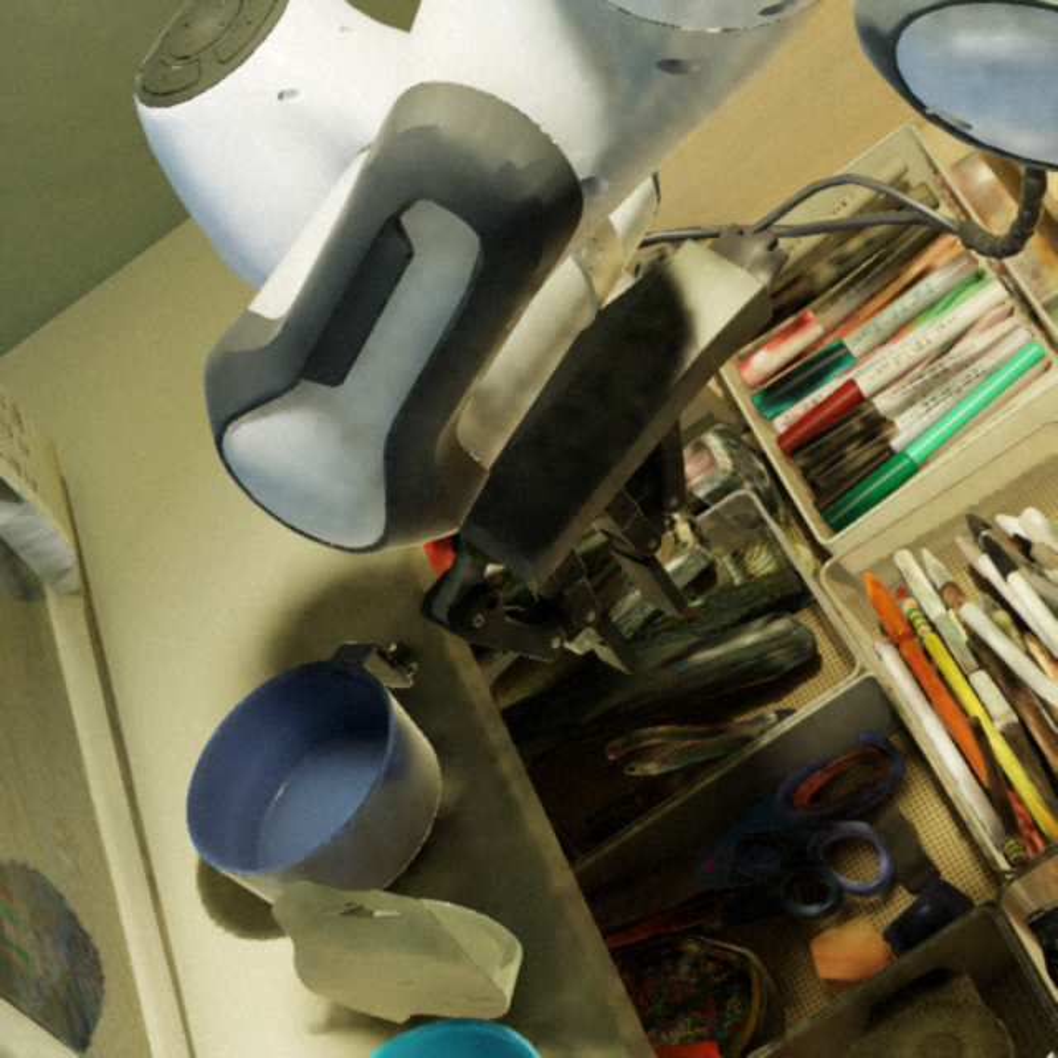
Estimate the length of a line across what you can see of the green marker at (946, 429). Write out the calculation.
True size ~ 13.7 cm
Opposite edges: (829, 527), (1043, 350)
Apparent size = sqrt((1043 - 829)**2 + (527 - 350)**2) = 278 px
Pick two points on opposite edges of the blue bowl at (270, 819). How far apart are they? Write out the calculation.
True size ~ 11.2 cm
Opposite edges: (186, 820), (429, 745)
Apparent size = sqrt((429 - 186)**2 + (820 - 745)**2) = 254 px
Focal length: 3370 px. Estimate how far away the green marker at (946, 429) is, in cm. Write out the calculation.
Distance from the camera = focal length * true size / apparent size = 3370 * 13.7 / 278 = 166.1 cm
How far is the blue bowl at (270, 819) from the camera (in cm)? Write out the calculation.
Distance from the camera = focal length * true size / apparent size = 3370 * 11.2 / 254 = 148.6 cm
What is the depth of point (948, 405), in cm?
167.3
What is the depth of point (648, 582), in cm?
137.0
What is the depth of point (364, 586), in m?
1.572
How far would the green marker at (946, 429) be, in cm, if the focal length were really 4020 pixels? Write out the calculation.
Distance from the camera = focal length * true size / apparent size = 4020 * 13.7 / 278 = 198.1 cm
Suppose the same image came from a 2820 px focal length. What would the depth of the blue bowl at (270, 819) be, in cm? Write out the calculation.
Distance from the camera = focal length * true size / apparent size = 2820 * 11.2 / 254 = 124.3 cm
